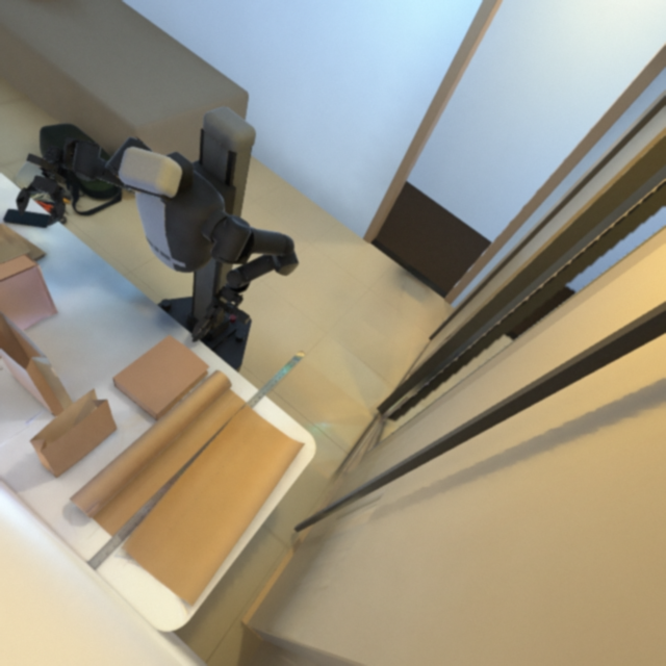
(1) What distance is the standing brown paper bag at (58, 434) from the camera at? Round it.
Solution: Around 1.2 meters
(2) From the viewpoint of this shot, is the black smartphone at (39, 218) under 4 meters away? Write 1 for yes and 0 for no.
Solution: 1
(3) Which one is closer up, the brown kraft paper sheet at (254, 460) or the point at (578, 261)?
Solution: The point at (578, 261)
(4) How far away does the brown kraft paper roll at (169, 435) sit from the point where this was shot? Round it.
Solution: Around 1.4 meters
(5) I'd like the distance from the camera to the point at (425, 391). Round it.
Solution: Around 2.0 meters
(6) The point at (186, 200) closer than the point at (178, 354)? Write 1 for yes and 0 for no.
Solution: 1
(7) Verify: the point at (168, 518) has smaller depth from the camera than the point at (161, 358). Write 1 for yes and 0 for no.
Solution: 1
